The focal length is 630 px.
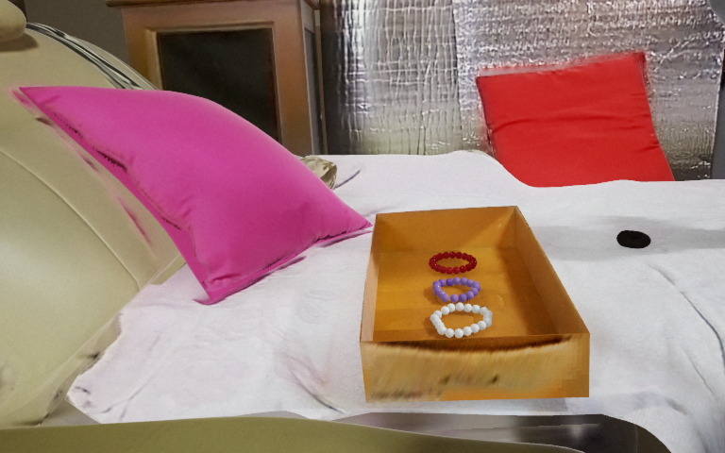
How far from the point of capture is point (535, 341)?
54.3 cm

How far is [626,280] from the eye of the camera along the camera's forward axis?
31.00 inches

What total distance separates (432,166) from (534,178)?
0.33 m

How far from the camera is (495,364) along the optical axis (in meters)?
0.55

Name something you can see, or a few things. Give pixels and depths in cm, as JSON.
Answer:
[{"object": "pink cushion", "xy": [178, 175], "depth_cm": 84.0}, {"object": "purple bead bracelet", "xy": [437, 290], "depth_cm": 76.0}, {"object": "dark hair tie", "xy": [638, 238], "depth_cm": 93.1}, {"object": "white bead bracelet", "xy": [464, 331], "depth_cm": 66.5}, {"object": "red bead bracelet", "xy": [446, 270], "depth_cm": 82.0}]

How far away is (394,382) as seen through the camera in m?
0.56

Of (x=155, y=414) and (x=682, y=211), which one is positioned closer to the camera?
(x=155, y=414)

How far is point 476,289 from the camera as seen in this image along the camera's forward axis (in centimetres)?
75.3

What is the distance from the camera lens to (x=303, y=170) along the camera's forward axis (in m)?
1.04

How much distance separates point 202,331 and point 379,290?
0.22m

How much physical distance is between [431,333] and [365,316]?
0.09m

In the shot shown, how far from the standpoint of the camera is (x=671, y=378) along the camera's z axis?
1.966 ft

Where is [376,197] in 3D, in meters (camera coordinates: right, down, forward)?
(0.027, -0.057, 1.242)

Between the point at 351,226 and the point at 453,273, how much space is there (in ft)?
0.93

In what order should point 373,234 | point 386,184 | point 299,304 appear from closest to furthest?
point 299,304, point 373,234, point 386,184

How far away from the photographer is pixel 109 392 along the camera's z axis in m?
0.63

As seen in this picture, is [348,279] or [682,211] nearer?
[348,279]

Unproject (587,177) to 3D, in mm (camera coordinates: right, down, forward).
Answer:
(528, -114, 1473)
